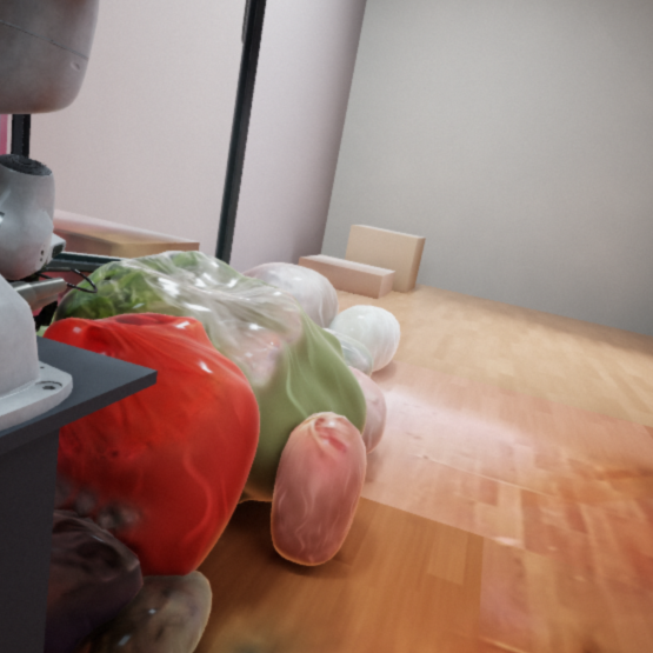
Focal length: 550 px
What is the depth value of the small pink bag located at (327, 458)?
0.848 m
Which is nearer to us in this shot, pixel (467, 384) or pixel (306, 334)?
pixel (306, 334)
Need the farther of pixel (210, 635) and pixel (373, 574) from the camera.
pixel (373, 574)
